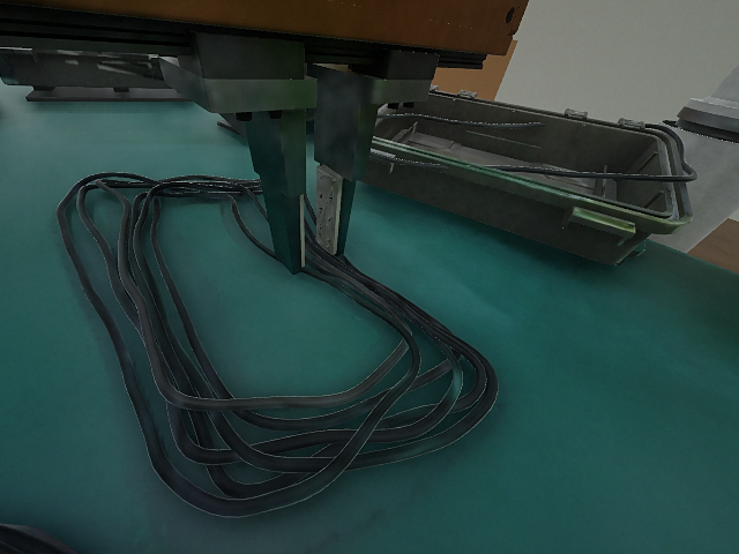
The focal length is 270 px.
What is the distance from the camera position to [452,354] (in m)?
0.096

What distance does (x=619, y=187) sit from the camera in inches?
7.49

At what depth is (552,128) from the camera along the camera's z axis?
19.5 centimetres

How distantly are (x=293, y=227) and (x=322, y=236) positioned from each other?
2.8 centimetres

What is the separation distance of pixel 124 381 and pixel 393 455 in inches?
3.18

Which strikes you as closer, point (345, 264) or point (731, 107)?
point (345, 264)

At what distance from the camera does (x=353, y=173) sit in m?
0.100

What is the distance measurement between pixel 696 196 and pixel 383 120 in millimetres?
547

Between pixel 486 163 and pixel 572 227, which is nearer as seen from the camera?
pixel 572 227

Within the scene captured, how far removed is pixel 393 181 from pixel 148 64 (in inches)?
12.46

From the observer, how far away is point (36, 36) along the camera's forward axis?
3.6 centimetres

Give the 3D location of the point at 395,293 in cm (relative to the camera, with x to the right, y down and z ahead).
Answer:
(0.9, 0.7, 11.6)

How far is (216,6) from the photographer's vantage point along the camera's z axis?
0.141ft

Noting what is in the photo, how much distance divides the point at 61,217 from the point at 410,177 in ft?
0.613

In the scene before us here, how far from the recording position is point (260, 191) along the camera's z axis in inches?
6.59

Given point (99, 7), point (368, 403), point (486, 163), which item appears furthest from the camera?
point (486, 163)

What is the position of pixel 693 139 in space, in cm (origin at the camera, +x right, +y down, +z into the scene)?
(46.3, -20.1, 44.1)

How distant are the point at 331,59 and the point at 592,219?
12.8 centimetres

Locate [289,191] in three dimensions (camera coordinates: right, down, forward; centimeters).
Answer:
(-2.7, -2.8, 8.4)

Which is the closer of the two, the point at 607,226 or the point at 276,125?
the point at 276,125

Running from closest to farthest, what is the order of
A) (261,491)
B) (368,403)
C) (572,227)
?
1. (261,491)
2. (368,403)
3. (572,227)

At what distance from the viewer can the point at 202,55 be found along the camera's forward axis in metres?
0.047

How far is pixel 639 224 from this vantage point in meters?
0.130
